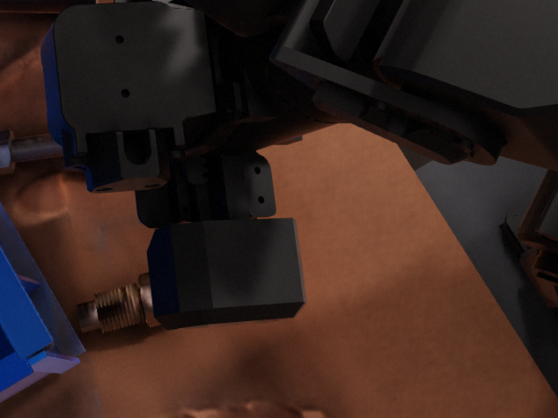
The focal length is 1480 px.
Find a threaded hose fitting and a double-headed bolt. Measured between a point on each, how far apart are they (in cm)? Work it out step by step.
Threaded hose fitting: at (117, 301), depth ~ 66.1 cm
Double-headed bolt: at (33, 148), depth ~ 67.9 cm
Gap in the image plane ~ 7.8 cm
Depth gap = 67.9 - 66.1 = 1.8 cm
Distance = sqrt(gap in the image plane**2 + depth gap**2) = sqrt(7.8**2 + 1.8**2) = 8.0 cm
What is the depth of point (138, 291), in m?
0.679
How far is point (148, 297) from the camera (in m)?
0.658
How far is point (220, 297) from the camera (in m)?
0.558
